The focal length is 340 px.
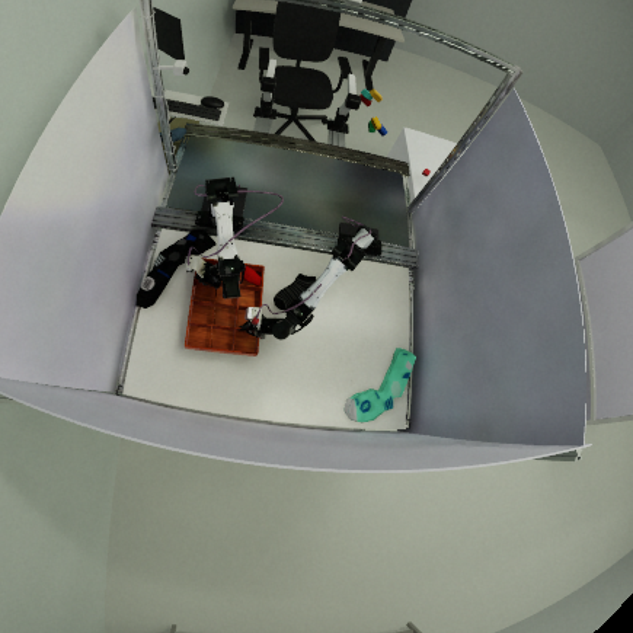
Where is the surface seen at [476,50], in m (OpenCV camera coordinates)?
(0.517, -0.738, 0.718)

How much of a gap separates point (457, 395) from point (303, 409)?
1.831 feet

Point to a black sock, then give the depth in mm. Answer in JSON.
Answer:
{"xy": [152, 280], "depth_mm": 1222}

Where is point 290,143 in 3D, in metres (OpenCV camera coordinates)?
(-0.111, -0.860, 1.556)

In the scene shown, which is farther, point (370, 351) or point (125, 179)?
point (370, 351)

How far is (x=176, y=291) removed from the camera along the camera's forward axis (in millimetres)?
1251

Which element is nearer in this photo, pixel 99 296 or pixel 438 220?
pixel 99 296

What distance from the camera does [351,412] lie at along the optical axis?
1.292m

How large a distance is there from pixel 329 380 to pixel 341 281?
410 mm

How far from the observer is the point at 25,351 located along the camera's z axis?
530mm

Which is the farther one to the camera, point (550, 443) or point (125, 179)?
point (125, 179)

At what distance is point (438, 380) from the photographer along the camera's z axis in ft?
4.060

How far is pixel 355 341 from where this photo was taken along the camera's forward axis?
1.378 metres

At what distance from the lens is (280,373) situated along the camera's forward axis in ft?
4.187

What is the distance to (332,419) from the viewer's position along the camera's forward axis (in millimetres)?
1281

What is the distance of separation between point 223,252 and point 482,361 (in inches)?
34.42

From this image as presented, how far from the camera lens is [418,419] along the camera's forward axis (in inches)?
52.22

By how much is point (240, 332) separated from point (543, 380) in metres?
1.003

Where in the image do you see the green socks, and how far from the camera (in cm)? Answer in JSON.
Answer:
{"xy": [403, 363], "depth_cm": 139.0}
